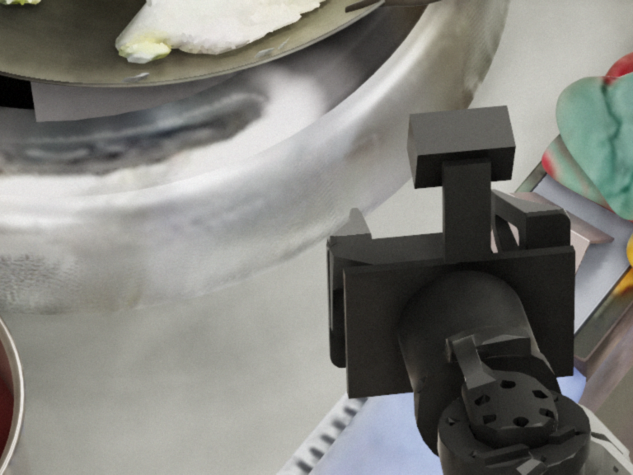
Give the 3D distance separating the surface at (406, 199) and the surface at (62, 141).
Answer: Straight line: 0.2 meters.
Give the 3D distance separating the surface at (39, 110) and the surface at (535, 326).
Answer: Straight line: 0.5 meters.
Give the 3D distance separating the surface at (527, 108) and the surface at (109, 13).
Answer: Straight line: 0.3 meters.
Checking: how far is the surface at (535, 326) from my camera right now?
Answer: That's 1.3 meters.
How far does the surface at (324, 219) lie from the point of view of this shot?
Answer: It's about 1.8 meters away.
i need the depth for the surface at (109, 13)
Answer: Roughly 1.8 meters from the viewpoint.
